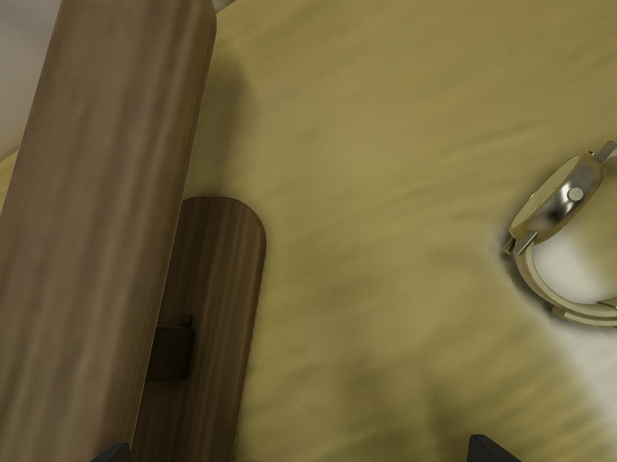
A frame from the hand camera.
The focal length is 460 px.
Q1. From where this photo was taken, how far away is the light strap watch at (533, 219)? Use meters. Digits only.
A1. 0.129

Q2. How far forward of the tool tip is the spot at (191, 32), along the tool axis? Use meters. Digits only.
A2. 0.081

Q3. How far left or right of the fingertips is the light strap watch at (533, 219)? Use meters.
A3. right by 0.066

